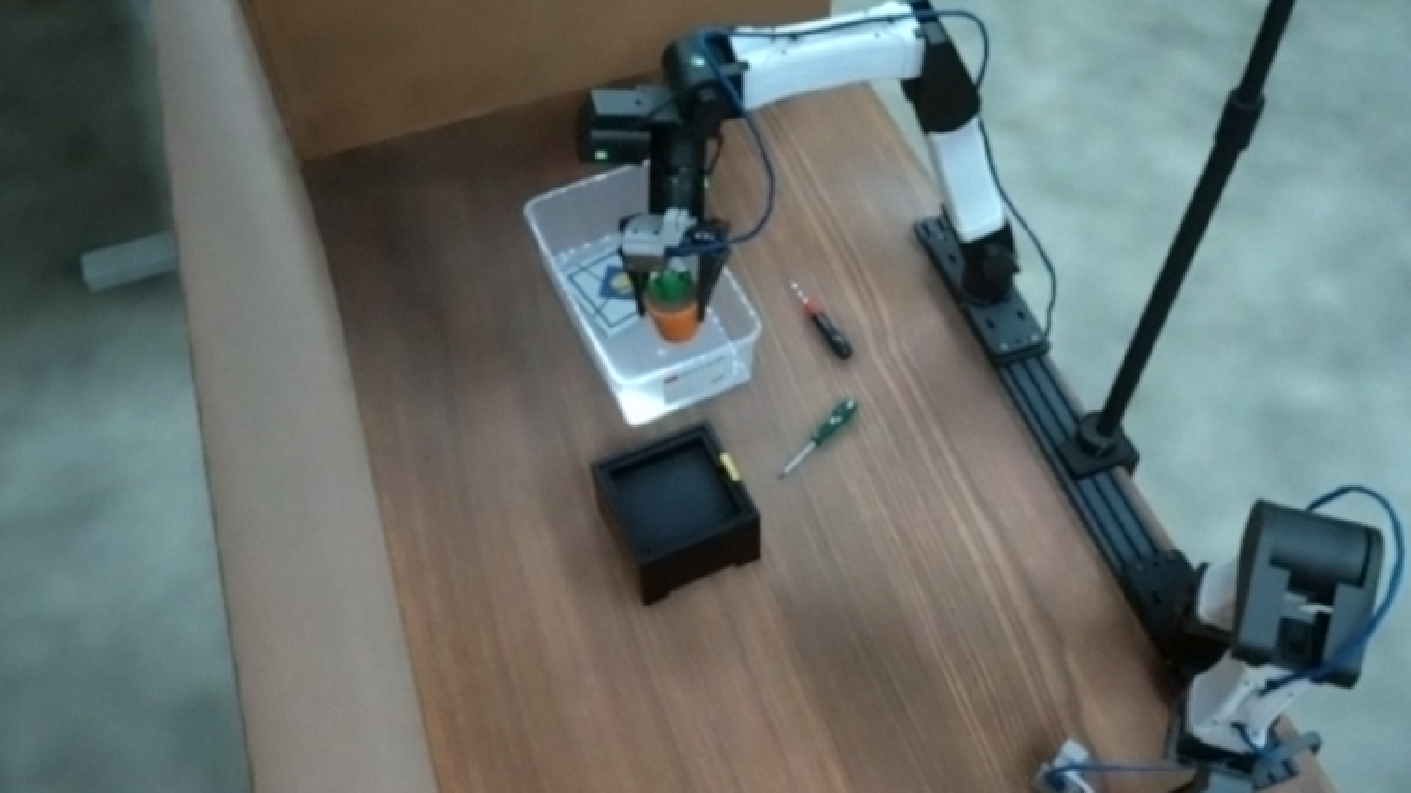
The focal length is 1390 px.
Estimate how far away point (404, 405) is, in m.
1.645
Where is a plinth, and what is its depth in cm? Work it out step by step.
Position in the image: (672, 508)
Edge pixels: (649, 440), (706, 576)
Size in pixels = √((706 - 649)² + (576 - 440)²) = 147 px
True size ≈ 15.7 cm
Depth = focal length × true size / size in pixels = 1390 × 15.7 / 147 = 148.5 cm
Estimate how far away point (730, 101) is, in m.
1.303
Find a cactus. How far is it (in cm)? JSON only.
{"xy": [672, 319], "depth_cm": 138.1}
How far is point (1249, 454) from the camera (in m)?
2.483
